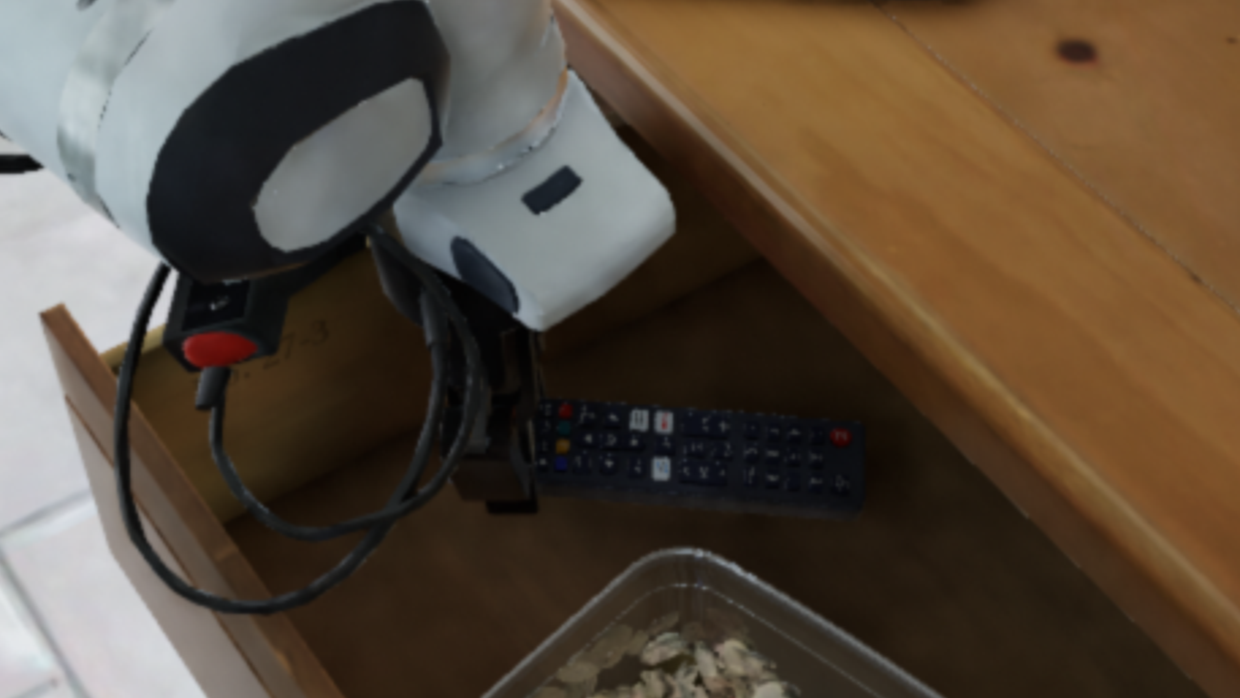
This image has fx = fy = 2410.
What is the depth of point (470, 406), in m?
0.824
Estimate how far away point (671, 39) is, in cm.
87.6
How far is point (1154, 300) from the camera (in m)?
0.777
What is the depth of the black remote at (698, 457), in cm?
106.8
